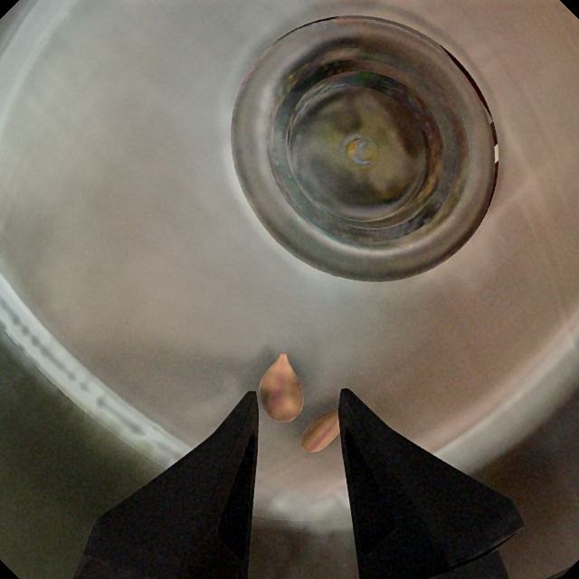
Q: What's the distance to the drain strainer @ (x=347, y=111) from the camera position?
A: About 108 millimeters.
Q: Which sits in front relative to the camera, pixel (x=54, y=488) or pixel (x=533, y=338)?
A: Pixel (x=54, y=488).
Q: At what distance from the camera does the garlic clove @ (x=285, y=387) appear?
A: About 103 millimeters.
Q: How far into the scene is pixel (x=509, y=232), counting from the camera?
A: About 92 millimeters.
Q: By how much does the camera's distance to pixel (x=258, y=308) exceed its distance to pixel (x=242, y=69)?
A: About 35 millimeters.
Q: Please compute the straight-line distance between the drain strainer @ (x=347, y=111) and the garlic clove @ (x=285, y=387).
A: About 126 millimeters.
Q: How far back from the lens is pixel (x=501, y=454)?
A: About 103 millimeters.
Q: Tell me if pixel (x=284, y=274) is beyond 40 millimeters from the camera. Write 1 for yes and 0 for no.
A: 1
